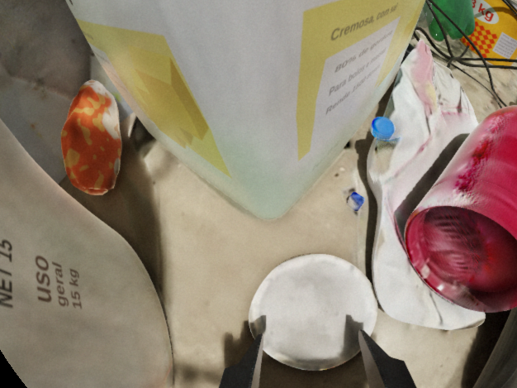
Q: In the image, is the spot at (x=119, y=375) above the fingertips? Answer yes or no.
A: No
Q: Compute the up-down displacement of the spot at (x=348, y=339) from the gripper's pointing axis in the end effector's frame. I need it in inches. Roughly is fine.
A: 1 down
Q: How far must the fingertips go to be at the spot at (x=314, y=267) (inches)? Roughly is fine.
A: 2
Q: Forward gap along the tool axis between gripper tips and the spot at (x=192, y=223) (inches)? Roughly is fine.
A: 3
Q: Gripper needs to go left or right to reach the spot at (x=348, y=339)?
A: right
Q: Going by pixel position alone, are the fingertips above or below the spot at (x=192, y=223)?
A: Below
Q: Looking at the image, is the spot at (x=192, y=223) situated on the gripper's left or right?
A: left
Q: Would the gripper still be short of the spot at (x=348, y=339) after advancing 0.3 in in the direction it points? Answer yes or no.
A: Yes
